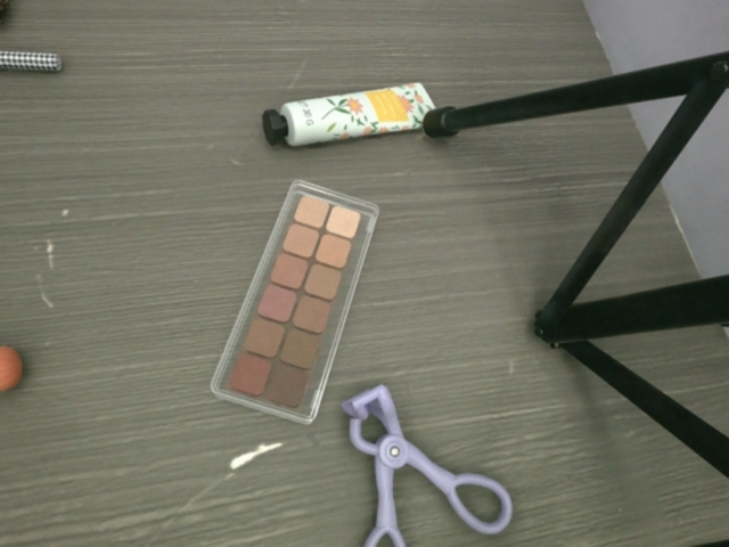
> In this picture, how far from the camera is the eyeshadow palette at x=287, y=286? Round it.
About 27 cm
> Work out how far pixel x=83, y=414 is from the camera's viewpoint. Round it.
About 25 cm
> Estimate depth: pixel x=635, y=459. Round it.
About 28 cm
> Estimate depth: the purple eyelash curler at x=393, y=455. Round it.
About 24 cm
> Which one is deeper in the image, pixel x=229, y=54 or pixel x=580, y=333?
Pixel x=229, y=54
